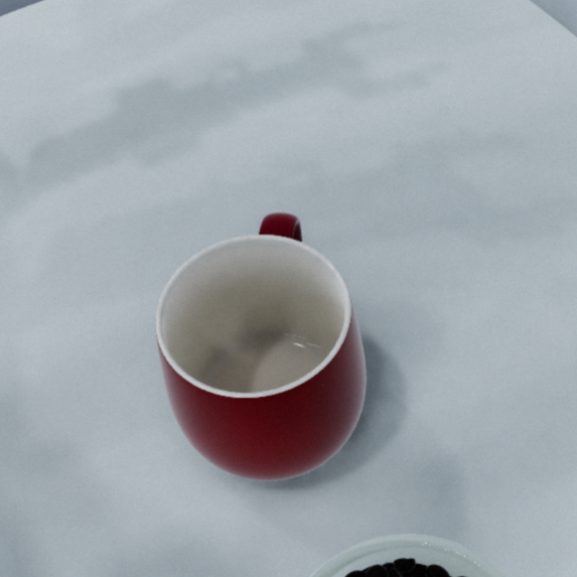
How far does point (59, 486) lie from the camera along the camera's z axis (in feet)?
0.991

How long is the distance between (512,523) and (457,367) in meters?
0.088

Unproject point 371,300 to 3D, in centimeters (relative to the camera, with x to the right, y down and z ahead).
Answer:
(4.6, 0.7, 35.6)

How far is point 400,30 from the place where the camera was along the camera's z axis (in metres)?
0.524

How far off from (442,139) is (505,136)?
0.153 ft

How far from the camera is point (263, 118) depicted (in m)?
0.458

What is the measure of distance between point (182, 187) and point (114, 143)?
0.078 meters

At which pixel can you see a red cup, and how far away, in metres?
[227,321], 0.326 metres

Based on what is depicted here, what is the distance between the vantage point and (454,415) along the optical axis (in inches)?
12.23

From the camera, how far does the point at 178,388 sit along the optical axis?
0.806 feet

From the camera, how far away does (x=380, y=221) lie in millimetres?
391

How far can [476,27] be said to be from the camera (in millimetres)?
525

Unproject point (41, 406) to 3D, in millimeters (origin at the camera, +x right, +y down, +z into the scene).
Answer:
(-135, 62, 330)

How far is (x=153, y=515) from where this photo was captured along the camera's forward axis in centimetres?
29.1
